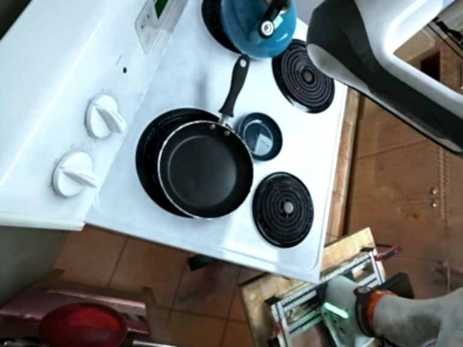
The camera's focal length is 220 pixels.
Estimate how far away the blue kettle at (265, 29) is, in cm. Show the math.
True size ≈ 17.6 cm
Edge pixels: (224, 29), (295, 29)
Size in the image = 295 - 224 = 71 px
Distance = focal length × true size / size in the image = 220 × 17.6 / 71 = 54.5 cm
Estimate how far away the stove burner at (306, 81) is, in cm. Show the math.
True size ≈ 18.8 cm
Edge pixels: (283, 55), (324, 101)
Size in the image = √((324 - 283)² + (101 - 55)²) = 62 px
Distance = focal length × true size / size in the image = 220 × 18.8 / 62 = 66.7 cm
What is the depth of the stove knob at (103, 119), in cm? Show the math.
True size ≈ 4.7 cm
Edge pixels: (93, 99), (110, 133)
Size in the image = √((110 - 93)² + (133 - 99)²) = 38 px
Distance = focal length × true size / size in the image = 220 × 4.7 / 38 = 27.2 cm
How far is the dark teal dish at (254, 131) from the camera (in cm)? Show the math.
True size ≈ 12.8 cm
Edge pixels: (248, 113), (274, 158)
Size in the image = √((274 - 248)² + (158 - 113)²) = 52 px
Distance = focal length × true size / size in the image = 220 × 12.8 / 52 = 54.2 cm
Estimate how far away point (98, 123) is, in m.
0.250
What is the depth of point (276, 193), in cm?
55.2
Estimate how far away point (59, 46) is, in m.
0.206
